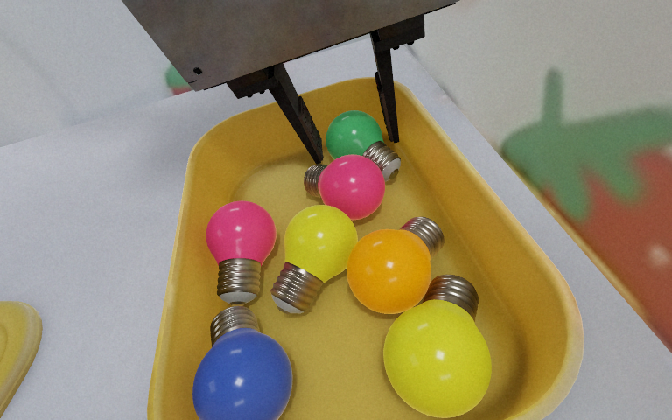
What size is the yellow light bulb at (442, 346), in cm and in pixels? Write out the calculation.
Real size ≈ 4.1 cm
Endpoints: (384, 358), (484, 338)
Size in pixels = √((484 - 384)² + (358 - 338)²) = 102 px
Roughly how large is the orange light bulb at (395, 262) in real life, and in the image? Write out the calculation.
Real size ≈ 4.0 cm
Endpoints: (353, 247), (431, 275)
Size in pixels = √((431 - 353)² + (275 - 247)²) = 83 px
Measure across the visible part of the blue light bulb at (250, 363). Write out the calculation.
Real size ≈ 3.9 cm
Endpoints: (200, 363), (290, 363)
Size in pixels = 290 - 200 = 90 px
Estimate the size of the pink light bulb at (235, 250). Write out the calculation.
Real size ≈ 5.9 cm
Endpoints: (220, 298), (251, 202)
Size in pixels = √((251 - 220)² + (298 - 202)²) = 101 px
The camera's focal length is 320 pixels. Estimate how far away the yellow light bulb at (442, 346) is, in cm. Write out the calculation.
Depth = focal length × real size / size in pixels = 320 × 4.1 / 102 = 12.9 cm
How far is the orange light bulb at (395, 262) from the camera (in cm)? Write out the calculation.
Depth = focal length × real size / size in pixels = 320 × 4.0 / 83 = 15.4 cm
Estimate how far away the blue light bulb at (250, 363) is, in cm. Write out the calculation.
Depth = focal length × real size / size in pixels = 320 × 3.9 / 90 = 13.9 cm
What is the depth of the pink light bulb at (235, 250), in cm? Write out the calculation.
Depth = focal length × real size / size in pixels = 320 × 5.9 / 101 = 18.7 cm
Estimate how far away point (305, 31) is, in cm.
15.9
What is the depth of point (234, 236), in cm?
18.6
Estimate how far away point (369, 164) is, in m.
0.20
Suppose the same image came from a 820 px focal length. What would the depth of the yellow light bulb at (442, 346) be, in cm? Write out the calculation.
Depth = focal length × real size / size in pixels = 820 × 4.1 / 102 = 33.0 cm
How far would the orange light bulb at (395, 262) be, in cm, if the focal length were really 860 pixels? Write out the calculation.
Depth = focal length × real size / size in pixels = 860 × 4.0 / 83 = 41.4 cm
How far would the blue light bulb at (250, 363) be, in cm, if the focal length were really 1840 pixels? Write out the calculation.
Depth = focal length × real size / size in pixels = 1840 × 3.9 / 90 = 79.7 cm
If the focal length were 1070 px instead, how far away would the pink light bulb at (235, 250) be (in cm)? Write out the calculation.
Depth = focal length × real size / size in pixels = 1070 × 5.9 / 101 = 62.5 cm
